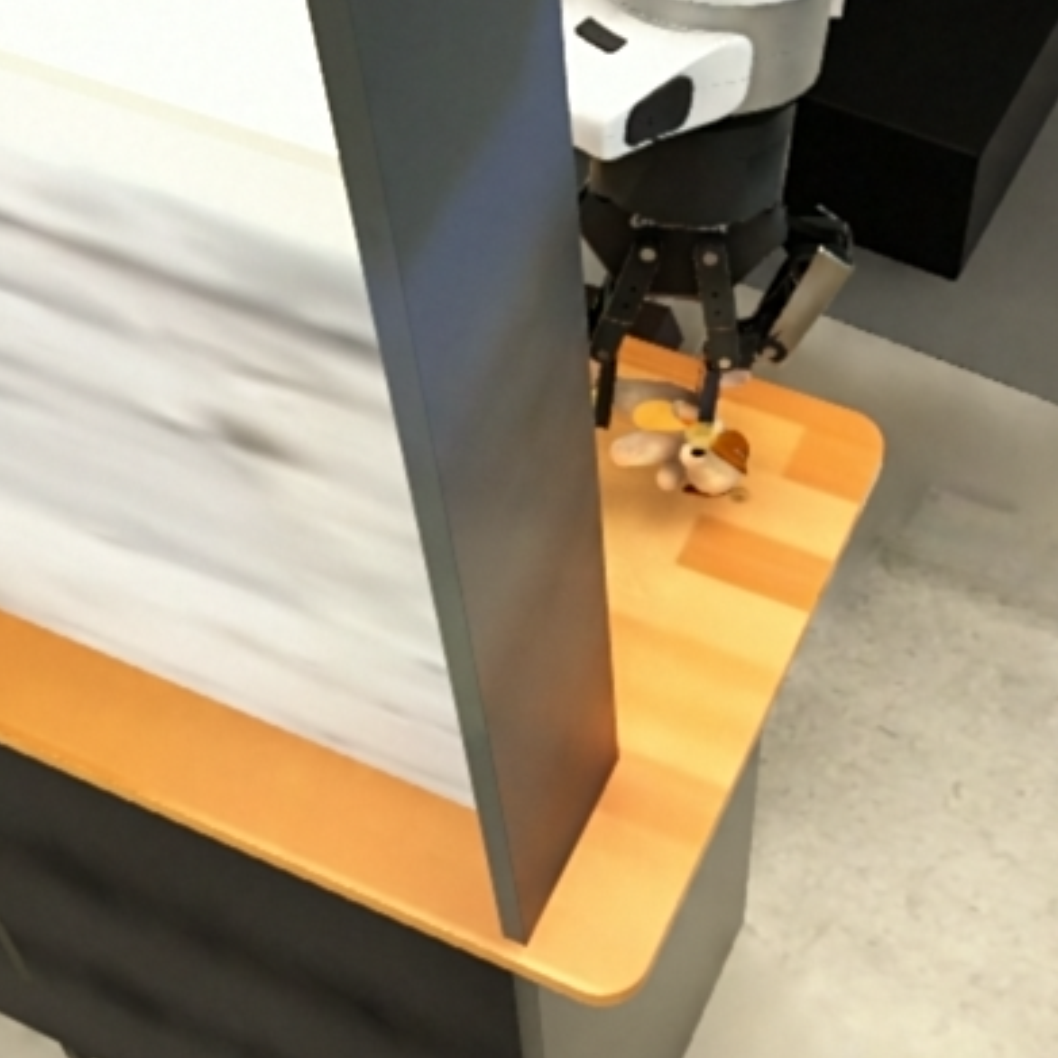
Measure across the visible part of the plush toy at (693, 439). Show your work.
True size: about 5.0 cm
Opposite edges: (633, 431), (749, 448)
Size in pixels = sqrt((749 - 633)^2 + (448 - 431)^2) = 117 px
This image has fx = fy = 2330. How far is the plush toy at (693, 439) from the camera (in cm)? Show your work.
Distance from the camera = focal length * true size / size in pixels = 2330 * 5.0 / 117 = 99.6 cm
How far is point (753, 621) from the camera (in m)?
0.992
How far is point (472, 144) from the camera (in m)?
0.555
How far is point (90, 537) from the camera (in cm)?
92.1
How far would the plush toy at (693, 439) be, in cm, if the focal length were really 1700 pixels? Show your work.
Distance from the camera = focal length * true size / size in pixels = 1700 * 5.0 / 117 = 72.6 cm
